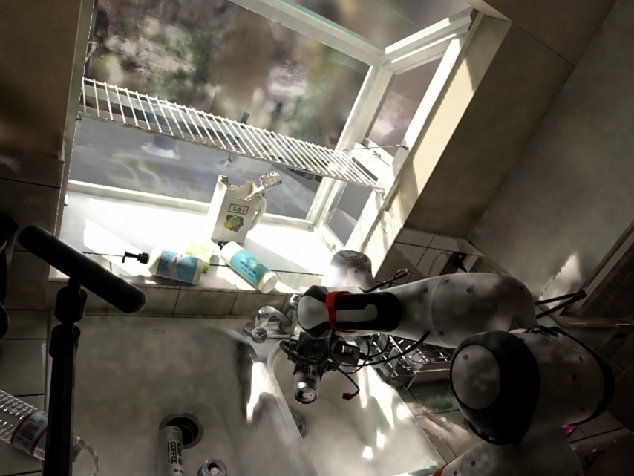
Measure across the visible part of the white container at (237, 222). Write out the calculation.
True span ≈ 19.8 cm
Edges: (227, 241), (245, 181)
Apparent span = sqrt((245 - 227)^2 + (241 - 181)^2) = 63 px
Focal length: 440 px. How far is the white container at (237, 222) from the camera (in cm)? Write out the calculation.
Distance = focal length * true span / apparent span = 440 * 19.8 / 63 = 138.3 cm
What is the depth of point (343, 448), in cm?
125.3
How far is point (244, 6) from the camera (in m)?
1.18
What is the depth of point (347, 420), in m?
1.35
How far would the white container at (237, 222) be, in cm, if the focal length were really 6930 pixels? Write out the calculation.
Distance = focal length * true span / apparent span = 6930 * 19.8 / 63 = 2178.0 cm
